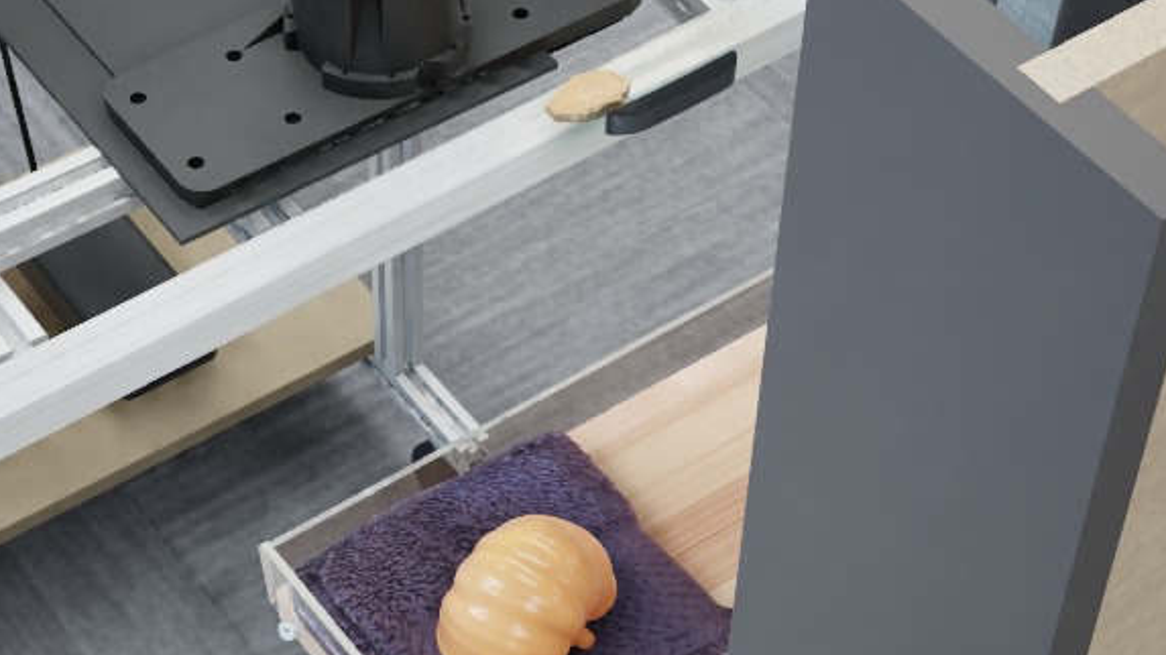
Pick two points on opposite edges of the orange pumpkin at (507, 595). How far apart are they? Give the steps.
Physical span ≈ 4.8 cm
Edge pixels: (458, 569), (594, 641)
Span in pixels = √((594 - 458)² + (641 - 569)²) = 154 px
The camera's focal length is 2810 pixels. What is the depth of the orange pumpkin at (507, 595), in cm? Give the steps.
Distance = focal length × physical span / span in pixels = 2810 × 4.8 / 154 = 87.6 cm
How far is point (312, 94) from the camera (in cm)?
101.5
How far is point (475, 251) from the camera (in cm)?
172.3
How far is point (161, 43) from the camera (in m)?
1.038
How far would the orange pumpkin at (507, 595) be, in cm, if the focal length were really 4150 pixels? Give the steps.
Distance = focal length × physical span / span in pixels = 4150 × 4.8 / 154 = 129.4 cm
